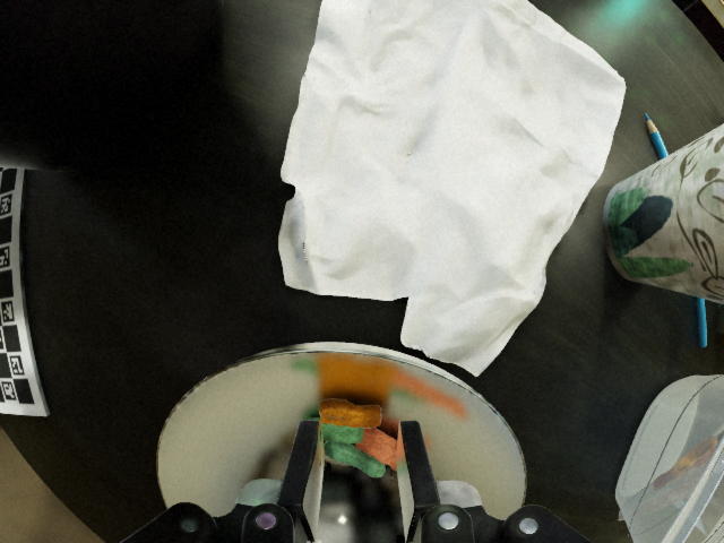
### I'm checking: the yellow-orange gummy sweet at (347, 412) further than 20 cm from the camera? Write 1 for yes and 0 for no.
0

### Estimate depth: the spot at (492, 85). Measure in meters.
That's 0.119 m.

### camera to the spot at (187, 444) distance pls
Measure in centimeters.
Approximately 8.9 cm.

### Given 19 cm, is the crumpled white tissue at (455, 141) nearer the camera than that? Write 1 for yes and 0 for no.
1

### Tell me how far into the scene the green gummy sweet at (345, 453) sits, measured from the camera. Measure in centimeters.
The camera is 12.2 cm from the green gummy sweet at (345, 453).

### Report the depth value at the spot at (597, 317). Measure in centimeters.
Looks like 13.3 cm.

